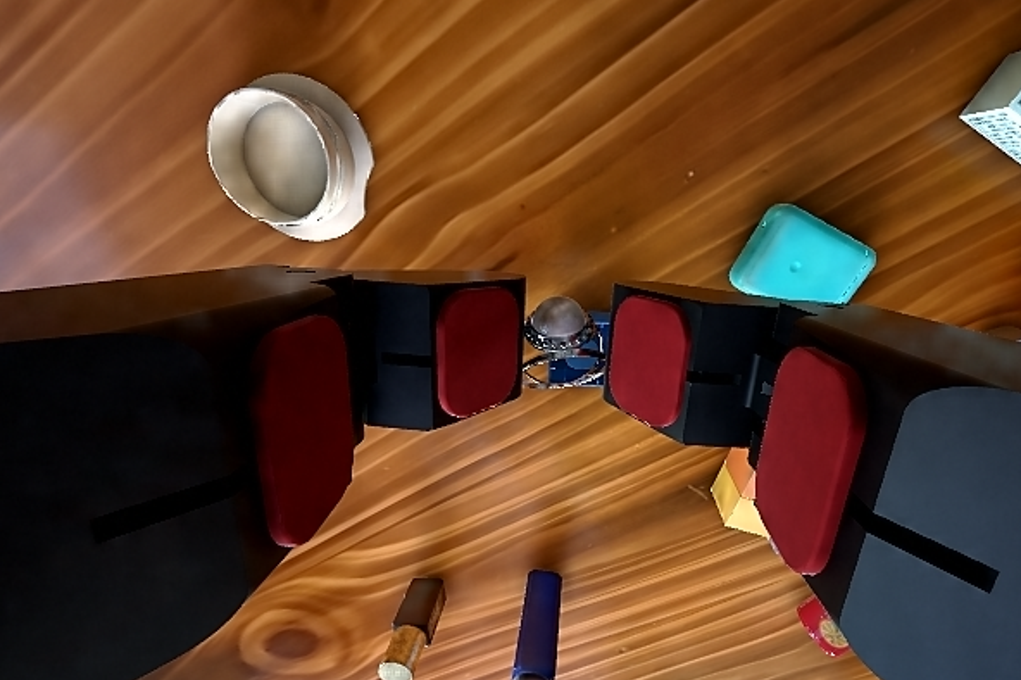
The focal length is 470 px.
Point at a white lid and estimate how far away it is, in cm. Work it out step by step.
Location: (278, 168)
Edge pixels: (260, 220), (327, 86)
Apparent size = sqrt((327 - 260)^2 + (220 - 86)^2) = 150 px
Physical size ≈ 6.3 cm
Depth = focal length * physical size / apparent size = 470 * 6.3 / 150 = 19.7 cm
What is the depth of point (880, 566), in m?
0.06
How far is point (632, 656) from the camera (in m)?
0.33
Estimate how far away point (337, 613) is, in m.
0.32
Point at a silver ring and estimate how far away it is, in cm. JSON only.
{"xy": [554, 337], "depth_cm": 14.6}
